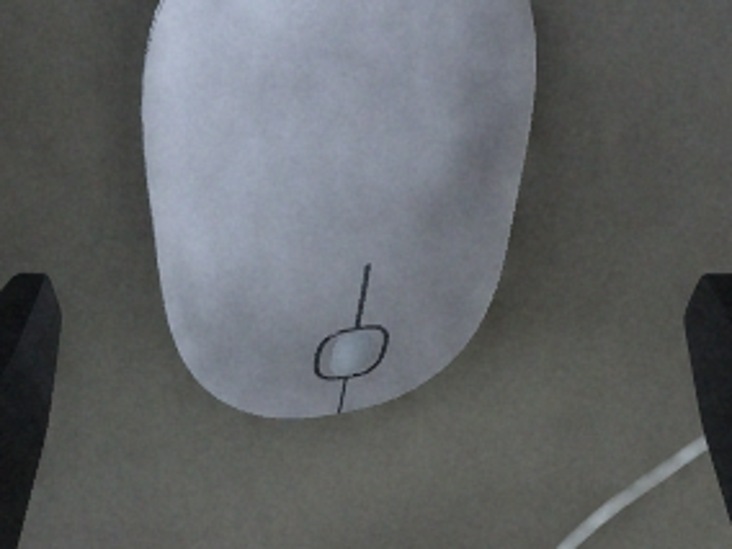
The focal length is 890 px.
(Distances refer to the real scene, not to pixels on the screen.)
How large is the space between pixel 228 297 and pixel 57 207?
3.3cm

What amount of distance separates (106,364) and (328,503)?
76mm

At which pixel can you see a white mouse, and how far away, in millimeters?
[297,101], 107 millimeters

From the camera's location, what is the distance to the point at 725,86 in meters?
0.160

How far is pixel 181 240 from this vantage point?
0.126 m

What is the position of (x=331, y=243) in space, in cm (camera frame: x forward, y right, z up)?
(12.1, -0.5, 0.4)

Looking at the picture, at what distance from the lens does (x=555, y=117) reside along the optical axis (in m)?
0.155

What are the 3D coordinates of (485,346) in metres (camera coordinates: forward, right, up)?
(0.194, 0.025, -0.015)

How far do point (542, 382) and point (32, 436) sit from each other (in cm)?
12.6

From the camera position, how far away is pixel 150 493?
0.199 metres

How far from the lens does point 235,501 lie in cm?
21.0

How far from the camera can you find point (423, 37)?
10.7 cm

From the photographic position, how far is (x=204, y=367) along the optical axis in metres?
0.149

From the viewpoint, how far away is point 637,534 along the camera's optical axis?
10.82 inches
